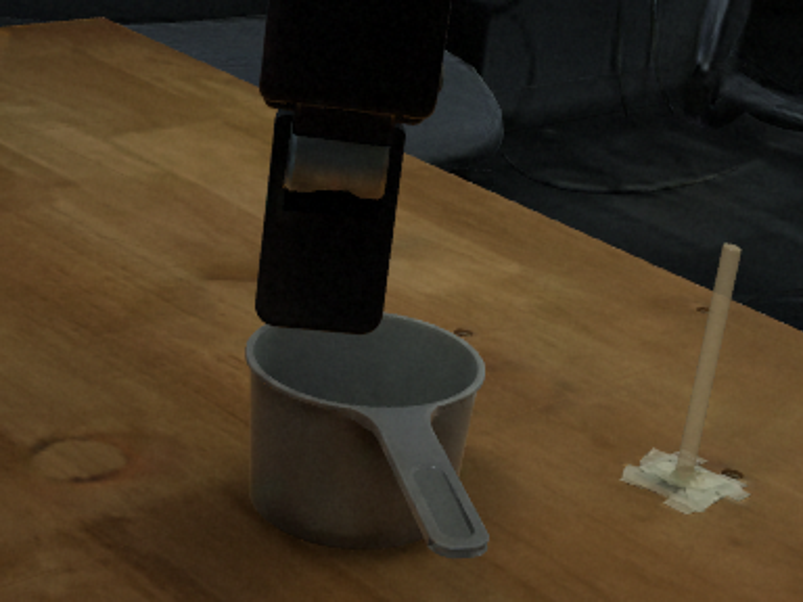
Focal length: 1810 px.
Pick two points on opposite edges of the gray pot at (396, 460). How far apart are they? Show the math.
Actual span ≈ 7.8 cm
Edges: (249, 439), (468, 433)
Span in the image = √((468 - 249)² + (439 - 433)²) = 219 px
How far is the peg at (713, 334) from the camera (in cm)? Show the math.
Actual span ≈ 9.7 cm
Edges: (683, 480), (732, 244)
Span in the image = √((732 - 683)² + (480 - 244)²) = 241 px
Distance = focal length × actual span / span in the image = 1810 × 9.7 / 241 = 72.9 cm
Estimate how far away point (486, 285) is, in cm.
89.4
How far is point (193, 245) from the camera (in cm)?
89.3
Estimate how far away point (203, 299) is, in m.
0.833
